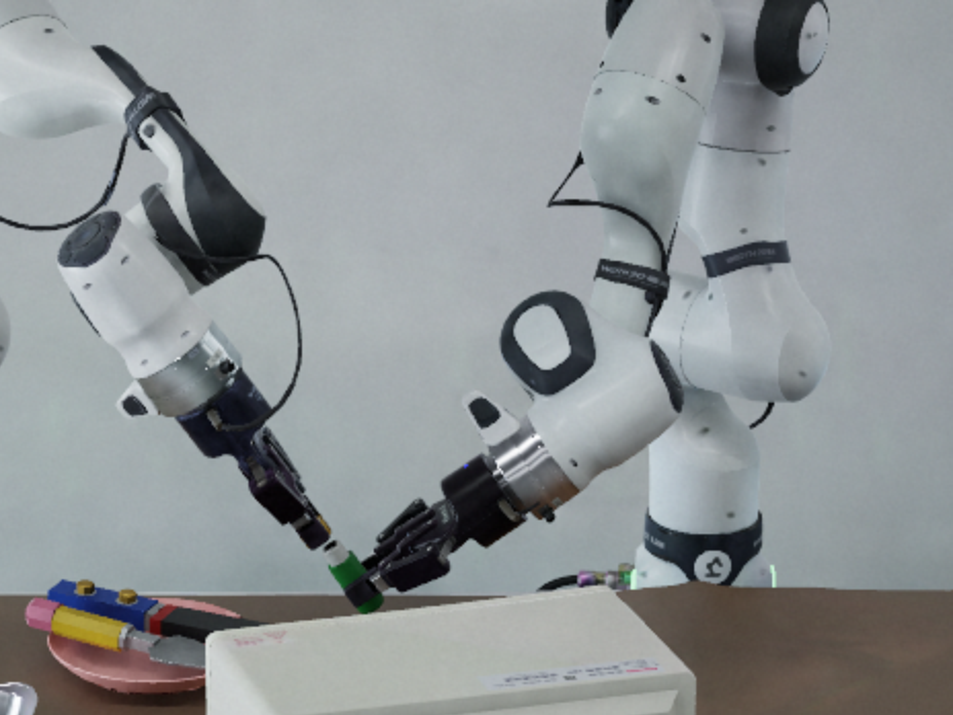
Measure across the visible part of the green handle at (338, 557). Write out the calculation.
Physical size ~ 4.2 cm
Opposite edges: (328, 543), (355, 580)
Apparent size = sqrt((355 - 328)**2 + (580 - 543)**2) = 46 px
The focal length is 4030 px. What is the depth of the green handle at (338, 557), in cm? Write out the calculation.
Depth = focal length * physical size / apparent size = 4030 * 4.2 / 46 = 368.0 cm
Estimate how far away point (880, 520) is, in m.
4.593
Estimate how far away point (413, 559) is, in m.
3.621
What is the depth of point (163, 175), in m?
4.420
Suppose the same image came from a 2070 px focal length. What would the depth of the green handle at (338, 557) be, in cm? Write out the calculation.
Depth = focal length * physical size / apparent size = 2070 * 4.2 / 46 = 189.0 cm
